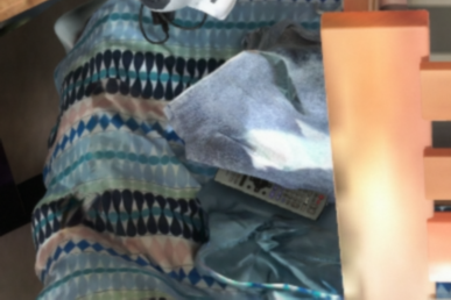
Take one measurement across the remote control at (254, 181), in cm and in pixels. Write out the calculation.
Physical span ≈ 19.1 cm
Edges: (218, 167), (323, 209)
Span in pixels = √((323 − 218)² + (209 − 167)²) = 113 px
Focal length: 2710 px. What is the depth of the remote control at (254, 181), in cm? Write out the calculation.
Depth = focal length × physical span ÷ span in pixels = 2710 × 19.1 ÷ 113 = 458.1 cm
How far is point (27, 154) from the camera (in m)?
5.341
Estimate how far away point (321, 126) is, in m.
4.479
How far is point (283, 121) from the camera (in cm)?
447.4
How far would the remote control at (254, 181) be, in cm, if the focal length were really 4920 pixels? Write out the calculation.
Depth = focal length × physical span ÷ span in pixels = 4920 × 19.1 ÷ 113 = 831.6 cm
